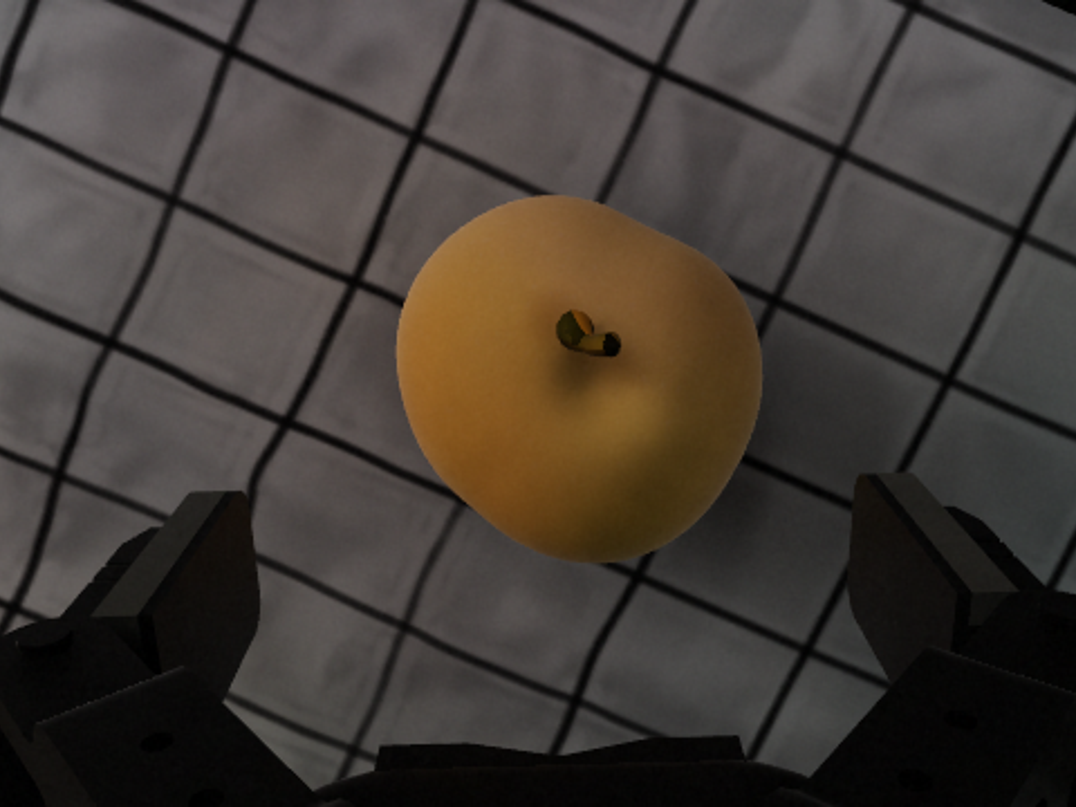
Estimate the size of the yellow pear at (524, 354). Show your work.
Physical size ~ 7.3 cm
Endpoints: (408, 296), (739, 462)
Size in the image = sqrt((739 - 408)**2 + (462 - 296)**2) = 370 px
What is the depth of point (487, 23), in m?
0.250
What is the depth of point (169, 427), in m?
0.264
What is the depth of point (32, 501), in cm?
26.7
